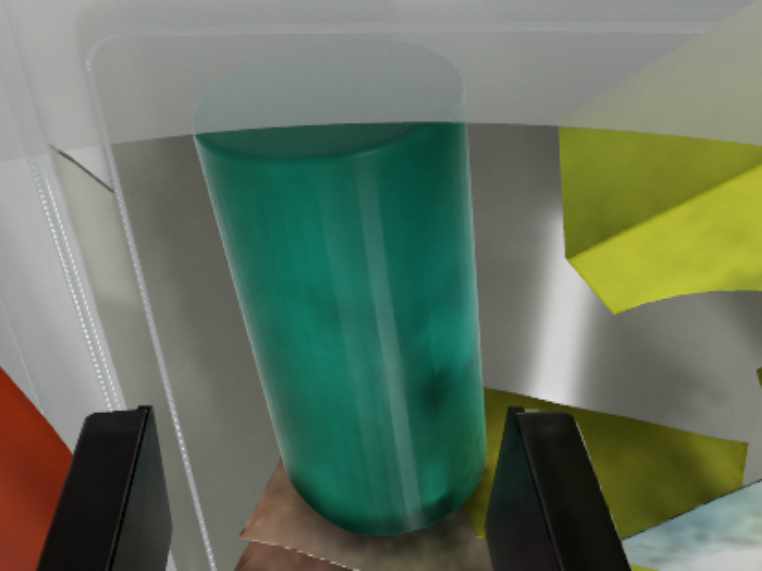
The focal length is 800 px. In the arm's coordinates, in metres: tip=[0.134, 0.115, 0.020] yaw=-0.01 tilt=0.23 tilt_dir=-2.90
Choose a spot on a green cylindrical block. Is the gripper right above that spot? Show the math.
Green cylindrical block: at (313, 262)
Spot straight below the gripper: (340, 411)
Error right in the picture ≈ -0.003 m
Error up in the picture ≈ 0.022 m
Picture right, in the arm's axes = (cos(yaw), sin(yaw)) = (cos(-0.01), sin(-0.01)) = (1.000, -0.010)
Picture up, in the arm's axes = (-sin(yaw), cos(yaw)) = (0.010, 1.000)
Move = error right × picture right + error up × picture up = -0.003 × (1.000, -0.010) + 0.022 × (0.010, 1.000) = (-0.003, 0.022) m
Target = tip + move = (0.134, 0.115) + (-0.003, 0.022) = (0.131, 0.137) m
Length of the move = √((-0.003)² + 0.022²) = 0.022 m
Lined up (within 0.02 m)? 0.022 ≥ 0.02, so no
